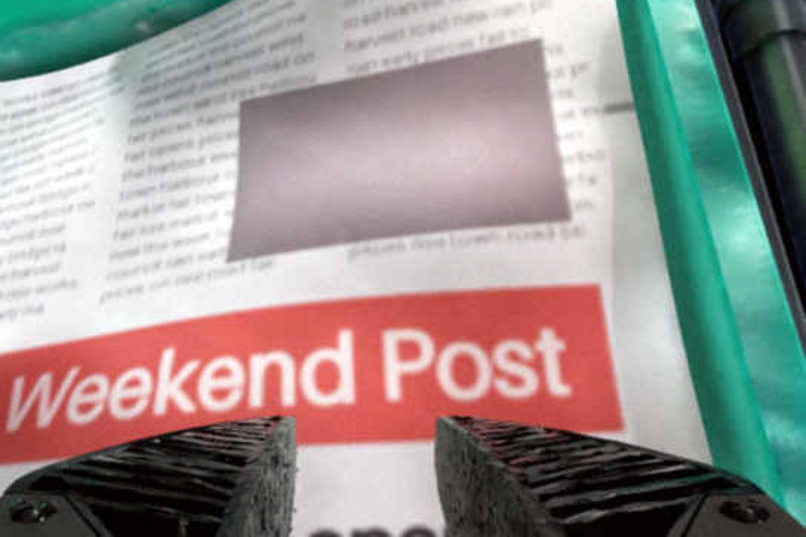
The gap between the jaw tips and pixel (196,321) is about 8.2 cm.
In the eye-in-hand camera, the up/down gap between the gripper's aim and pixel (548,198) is 3.6 cm up.
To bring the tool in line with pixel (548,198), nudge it right.
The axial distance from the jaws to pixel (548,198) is 7.1 cm.
